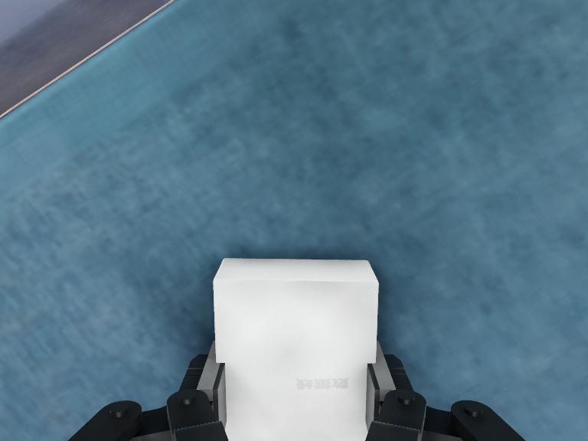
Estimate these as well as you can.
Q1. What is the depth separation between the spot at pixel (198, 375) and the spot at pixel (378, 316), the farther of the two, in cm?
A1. It's 2.7 centimetres deeper.

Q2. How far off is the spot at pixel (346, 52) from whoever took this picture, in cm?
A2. Its depth is about 18.4 centimetres.

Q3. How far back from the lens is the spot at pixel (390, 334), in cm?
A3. The camera is 20.6 centimetres from the spot at pixel (390, 334).

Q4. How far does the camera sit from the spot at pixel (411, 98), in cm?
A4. Around 18.7 centimetres.

